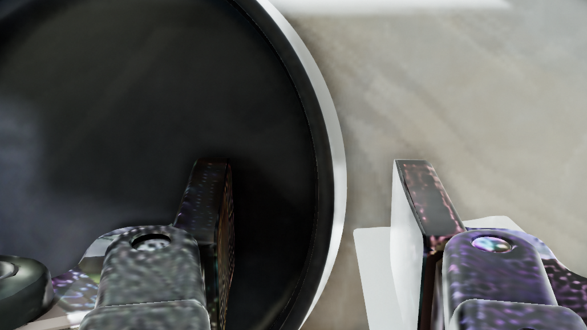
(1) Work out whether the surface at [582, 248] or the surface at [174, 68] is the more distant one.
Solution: surface at [582, 248]
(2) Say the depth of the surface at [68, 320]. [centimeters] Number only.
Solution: 8.3
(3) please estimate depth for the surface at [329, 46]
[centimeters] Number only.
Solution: 14.9
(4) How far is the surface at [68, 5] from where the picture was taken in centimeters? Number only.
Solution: 14.1
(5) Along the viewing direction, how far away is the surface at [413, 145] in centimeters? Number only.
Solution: 15.6
